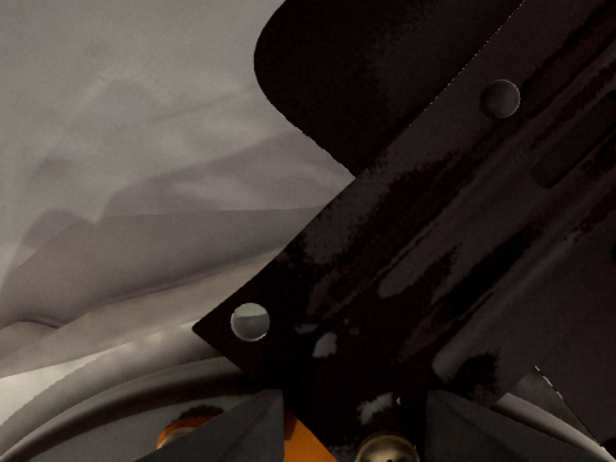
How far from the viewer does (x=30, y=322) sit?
0.474 ft

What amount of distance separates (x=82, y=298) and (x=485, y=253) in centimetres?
13.2

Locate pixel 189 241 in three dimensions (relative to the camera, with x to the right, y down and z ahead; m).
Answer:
(-0.038, 0.004, 0.138)

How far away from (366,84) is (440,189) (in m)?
0.023

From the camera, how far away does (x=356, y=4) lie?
7.6 cm

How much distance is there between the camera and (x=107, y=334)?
0.098m

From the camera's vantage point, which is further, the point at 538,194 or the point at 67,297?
the point at 67,297

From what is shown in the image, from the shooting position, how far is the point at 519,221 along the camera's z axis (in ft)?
0.210

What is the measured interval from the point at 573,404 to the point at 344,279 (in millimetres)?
42

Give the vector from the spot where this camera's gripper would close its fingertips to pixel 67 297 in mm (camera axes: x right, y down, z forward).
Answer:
(-87, -10, 78)

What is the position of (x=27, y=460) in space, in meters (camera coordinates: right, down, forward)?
(-0.049, 0.040, 0.077)

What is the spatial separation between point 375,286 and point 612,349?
40mm

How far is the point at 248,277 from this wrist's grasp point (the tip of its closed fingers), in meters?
0.049

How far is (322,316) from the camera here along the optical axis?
0.215 ft

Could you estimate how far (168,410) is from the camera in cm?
7.3

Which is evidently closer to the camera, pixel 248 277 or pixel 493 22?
pixel 493 22

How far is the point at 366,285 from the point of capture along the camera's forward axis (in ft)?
0.213

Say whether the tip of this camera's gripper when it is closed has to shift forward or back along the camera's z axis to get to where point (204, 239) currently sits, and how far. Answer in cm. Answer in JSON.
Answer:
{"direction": "forward", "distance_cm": 7.0}

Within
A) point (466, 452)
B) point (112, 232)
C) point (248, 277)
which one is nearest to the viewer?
point (466, 452)

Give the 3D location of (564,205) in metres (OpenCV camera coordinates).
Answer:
(0.040, -0.004, 0.062)

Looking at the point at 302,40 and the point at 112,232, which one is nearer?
the point at 302,40

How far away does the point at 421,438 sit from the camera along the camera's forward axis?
6.7cm

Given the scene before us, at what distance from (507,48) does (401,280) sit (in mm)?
40

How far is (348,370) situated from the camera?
6.7cm

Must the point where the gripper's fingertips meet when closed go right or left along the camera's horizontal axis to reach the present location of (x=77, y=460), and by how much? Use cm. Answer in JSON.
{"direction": "left", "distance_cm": 4.8}

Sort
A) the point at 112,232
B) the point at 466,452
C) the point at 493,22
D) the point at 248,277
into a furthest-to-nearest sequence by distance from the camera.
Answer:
the point at 112,232, the point at 248,277, the point at 493,22, the point at 466,452
